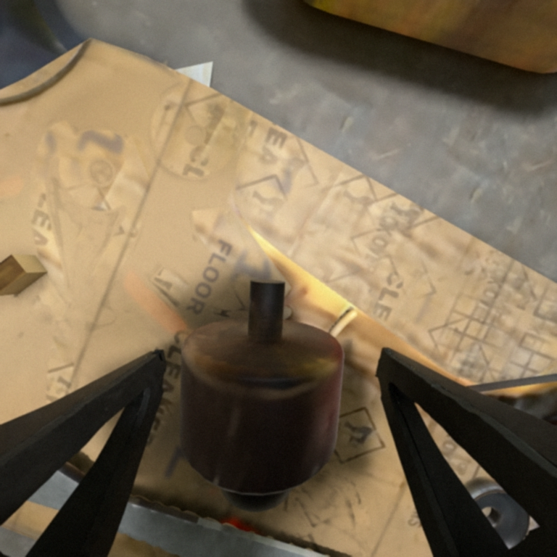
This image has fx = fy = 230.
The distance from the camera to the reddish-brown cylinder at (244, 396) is 6.3 cm.
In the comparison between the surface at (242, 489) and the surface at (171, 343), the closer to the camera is the surface at (242, 489).
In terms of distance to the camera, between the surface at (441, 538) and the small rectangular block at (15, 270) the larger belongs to the small rectangular block at (15, 270).
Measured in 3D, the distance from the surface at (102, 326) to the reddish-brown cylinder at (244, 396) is 10.4 cm.
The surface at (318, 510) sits 13.4 cm from the camera.
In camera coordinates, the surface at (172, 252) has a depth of 12.1 cm.
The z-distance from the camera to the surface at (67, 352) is 12.3 cm.
